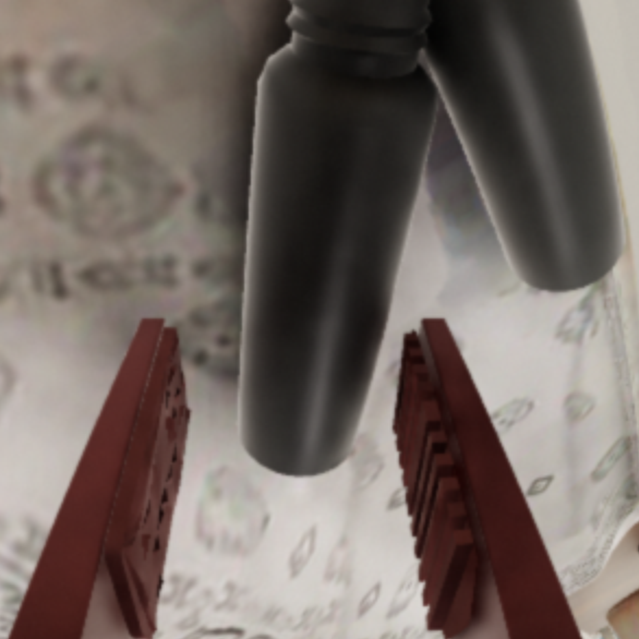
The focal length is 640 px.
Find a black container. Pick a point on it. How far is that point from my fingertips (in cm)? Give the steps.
Where the fingertips would meet: at (293, 378), depth ≈ 10.2 cm
Black container: at (374, 145), depth ≈ 7.2 cm
Forward = object depth − fingertip depth = 7.2 − 10.2 = -3.0 cm
Right of the fingertips ≈ 0.9 cm
Down from the fingertips ≈ -3.3 cm
Distance = √(forward² + right² + down²) = √((-3.0)² + 0.9² + (-3.3)²) = 4.5 cm
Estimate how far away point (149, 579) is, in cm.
6.9
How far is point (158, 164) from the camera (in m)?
0.091
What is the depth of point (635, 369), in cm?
16.5
